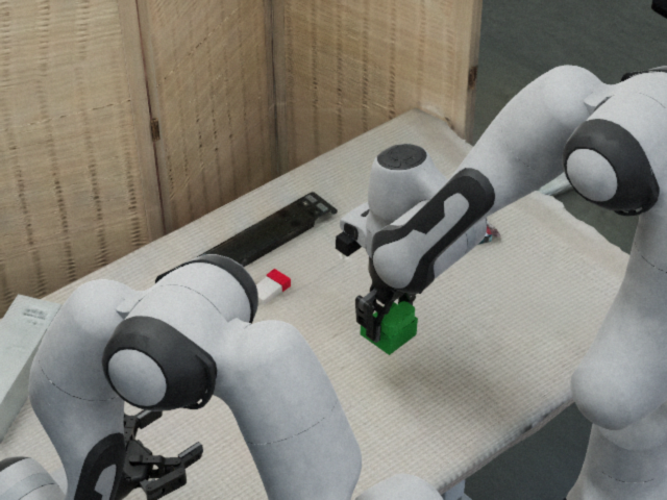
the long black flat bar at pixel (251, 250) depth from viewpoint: 242 cm
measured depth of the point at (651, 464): 186 cm
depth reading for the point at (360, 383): 222 cm
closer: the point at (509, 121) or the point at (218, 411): the point at (509, 121)
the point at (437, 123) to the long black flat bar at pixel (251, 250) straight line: 52 cm
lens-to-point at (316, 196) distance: 253 cm
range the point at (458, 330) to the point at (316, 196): 40 cm
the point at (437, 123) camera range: 273 cm
